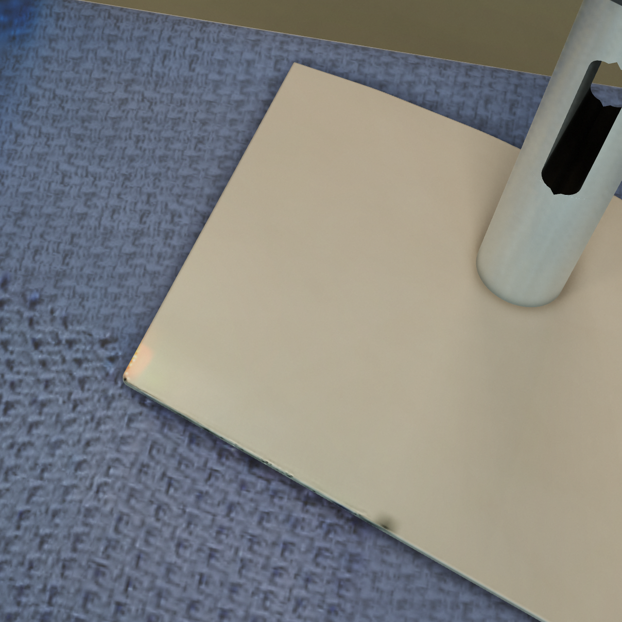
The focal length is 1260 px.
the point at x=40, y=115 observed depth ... 497mm
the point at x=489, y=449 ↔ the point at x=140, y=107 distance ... 194mm
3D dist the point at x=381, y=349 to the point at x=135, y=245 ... 101mm
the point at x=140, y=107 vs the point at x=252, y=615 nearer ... the point at x=252, y=615
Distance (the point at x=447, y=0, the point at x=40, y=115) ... 1099mm
